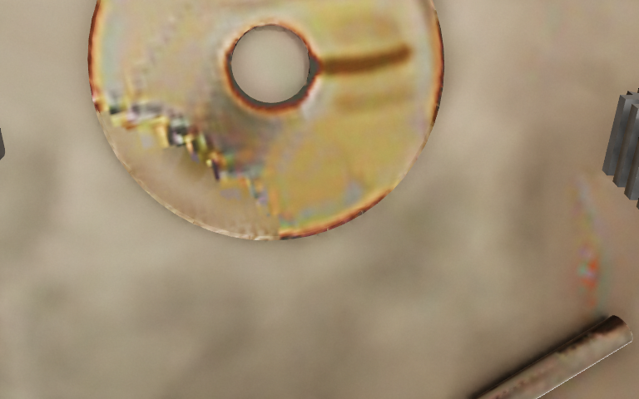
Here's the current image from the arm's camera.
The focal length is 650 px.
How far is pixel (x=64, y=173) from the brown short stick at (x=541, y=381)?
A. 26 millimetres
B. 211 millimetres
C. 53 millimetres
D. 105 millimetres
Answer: D
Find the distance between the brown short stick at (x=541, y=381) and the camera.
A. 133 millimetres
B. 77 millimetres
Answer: A
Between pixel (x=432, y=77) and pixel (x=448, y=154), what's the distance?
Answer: 16 millimetres
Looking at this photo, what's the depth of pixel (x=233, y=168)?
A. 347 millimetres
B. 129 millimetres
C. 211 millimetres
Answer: B
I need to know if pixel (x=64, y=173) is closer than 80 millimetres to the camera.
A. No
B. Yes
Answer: A
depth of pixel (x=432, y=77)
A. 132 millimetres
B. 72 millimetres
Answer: A
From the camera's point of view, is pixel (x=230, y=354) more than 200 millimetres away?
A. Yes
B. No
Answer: B
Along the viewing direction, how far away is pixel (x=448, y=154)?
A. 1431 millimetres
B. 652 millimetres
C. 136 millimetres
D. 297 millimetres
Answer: C
